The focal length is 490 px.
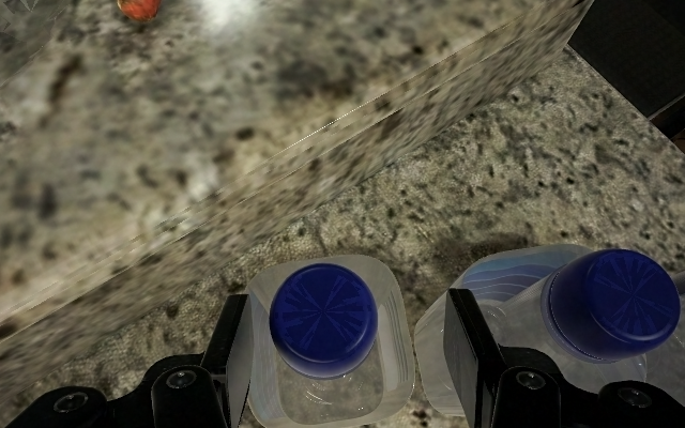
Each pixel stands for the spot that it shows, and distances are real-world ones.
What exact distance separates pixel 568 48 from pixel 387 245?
0.224 m

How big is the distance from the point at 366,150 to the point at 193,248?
4.67 inches

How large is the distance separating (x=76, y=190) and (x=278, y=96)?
0.099 metres

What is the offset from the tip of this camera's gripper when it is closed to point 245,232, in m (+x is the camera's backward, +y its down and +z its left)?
(-0.147, -0.020, 0.061)

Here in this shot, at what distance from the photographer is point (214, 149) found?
0.222 meters

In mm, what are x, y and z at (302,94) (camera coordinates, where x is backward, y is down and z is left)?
(-234, -57, 19)

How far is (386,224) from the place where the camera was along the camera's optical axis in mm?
333

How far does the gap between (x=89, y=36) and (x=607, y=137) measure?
34.4 cm

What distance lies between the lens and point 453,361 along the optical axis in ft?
0.440

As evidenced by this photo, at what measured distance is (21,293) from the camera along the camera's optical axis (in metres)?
0.197

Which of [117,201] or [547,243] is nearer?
[117,201]

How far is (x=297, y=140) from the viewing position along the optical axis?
0.226m

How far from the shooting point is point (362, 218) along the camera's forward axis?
1.095 feet

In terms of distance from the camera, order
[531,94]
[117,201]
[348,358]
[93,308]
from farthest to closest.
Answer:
[531,94]
[93,308]
[117,201]
[348,358]

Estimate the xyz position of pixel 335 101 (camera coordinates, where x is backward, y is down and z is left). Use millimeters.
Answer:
(-233, -54, 3)

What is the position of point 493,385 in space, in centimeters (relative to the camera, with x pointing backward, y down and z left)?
(-10.3, 3.6, -3.2)

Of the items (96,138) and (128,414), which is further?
(96,138)

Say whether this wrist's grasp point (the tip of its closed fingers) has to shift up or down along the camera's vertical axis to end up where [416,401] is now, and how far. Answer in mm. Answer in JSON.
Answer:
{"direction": "down", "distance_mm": 80}

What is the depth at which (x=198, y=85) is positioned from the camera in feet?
0.770

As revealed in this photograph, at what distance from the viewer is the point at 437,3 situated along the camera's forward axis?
10.09 inches

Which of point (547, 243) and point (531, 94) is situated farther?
point (531, 94)

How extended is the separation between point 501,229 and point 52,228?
26.3 cm

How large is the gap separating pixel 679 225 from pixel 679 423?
30.3 centimetres

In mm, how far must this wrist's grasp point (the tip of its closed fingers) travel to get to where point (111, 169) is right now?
134

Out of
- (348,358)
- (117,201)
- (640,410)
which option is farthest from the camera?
(117,201)

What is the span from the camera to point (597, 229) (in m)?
0.334

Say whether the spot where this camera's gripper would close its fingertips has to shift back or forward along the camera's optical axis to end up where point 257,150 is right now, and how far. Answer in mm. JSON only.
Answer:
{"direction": "forward", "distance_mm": 72}
